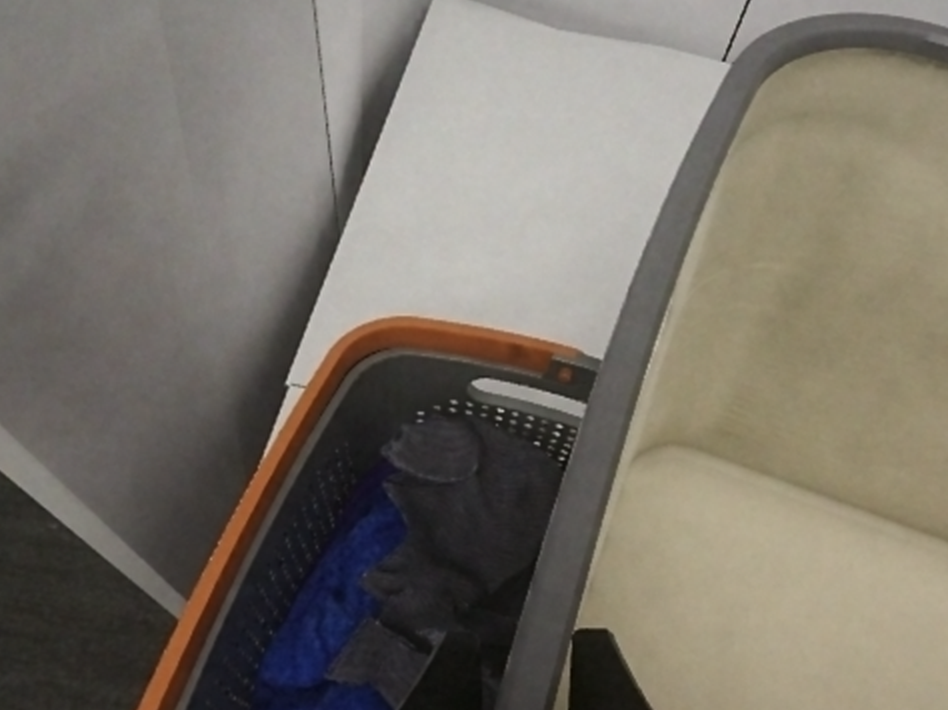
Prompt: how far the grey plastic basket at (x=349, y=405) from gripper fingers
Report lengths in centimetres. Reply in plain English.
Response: Roughly 31.8 centimeters.

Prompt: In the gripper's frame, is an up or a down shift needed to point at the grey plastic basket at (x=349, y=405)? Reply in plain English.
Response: Move the gripper down.

